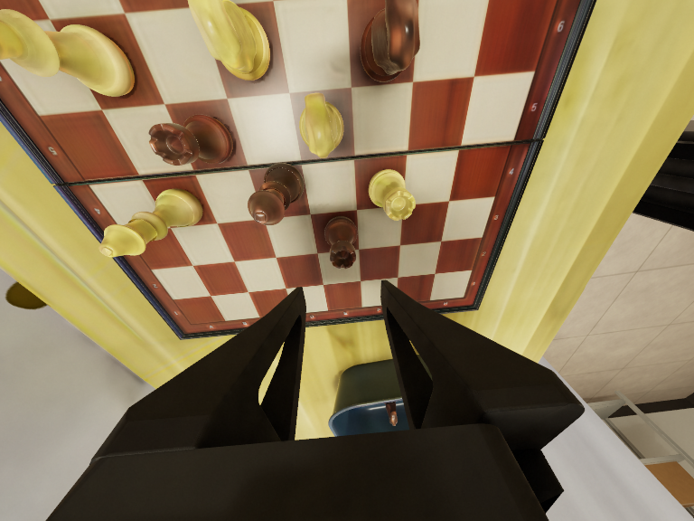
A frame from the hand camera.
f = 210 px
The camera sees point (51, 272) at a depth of 20 cm.
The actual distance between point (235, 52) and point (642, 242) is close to 198 cm.
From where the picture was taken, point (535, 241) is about 22 cm away.
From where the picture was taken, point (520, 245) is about 22 cm away.
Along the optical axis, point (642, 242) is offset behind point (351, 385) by 87 cm.
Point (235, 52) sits 8 cm from the camera.
